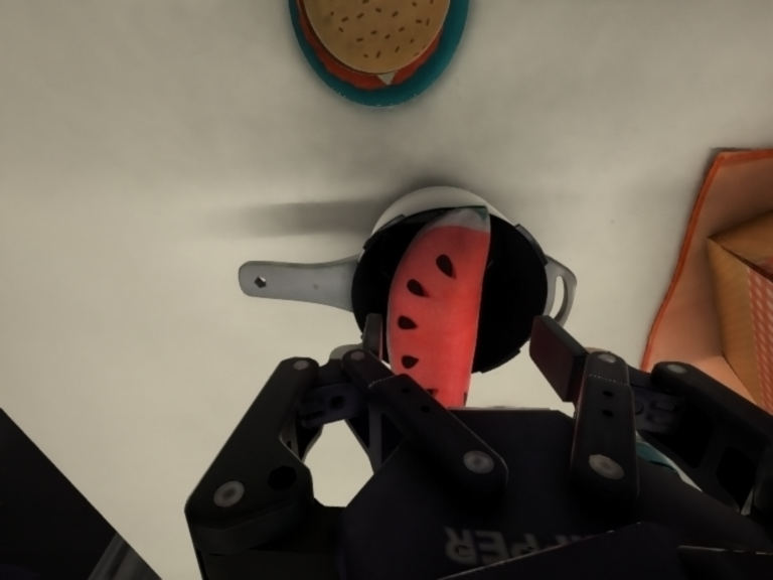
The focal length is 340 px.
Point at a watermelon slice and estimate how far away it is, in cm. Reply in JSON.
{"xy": [452, 243], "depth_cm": 17.3}
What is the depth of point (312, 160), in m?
0.244
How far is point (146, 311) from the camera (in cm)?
30.9
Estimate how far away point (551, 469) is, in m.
0.076
